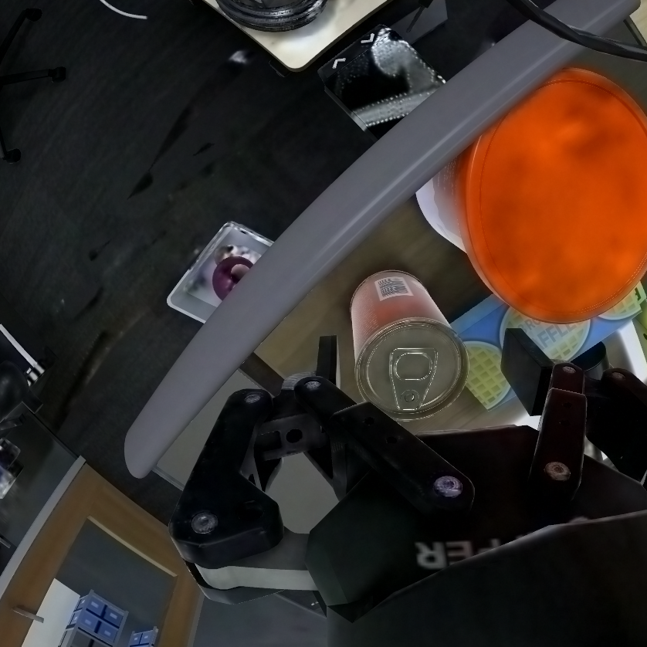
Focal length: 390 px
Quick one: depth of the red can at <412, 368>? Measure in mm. 173
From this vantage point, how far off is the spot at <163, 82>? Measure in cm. 106.0
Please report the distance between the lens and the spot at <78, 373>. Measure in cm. 150.2
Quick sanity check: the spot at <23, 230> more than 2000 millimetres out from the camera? No.
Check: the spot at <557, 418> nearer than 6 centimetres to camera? No.
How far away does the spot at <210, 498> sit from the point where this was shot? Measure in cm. 7.6
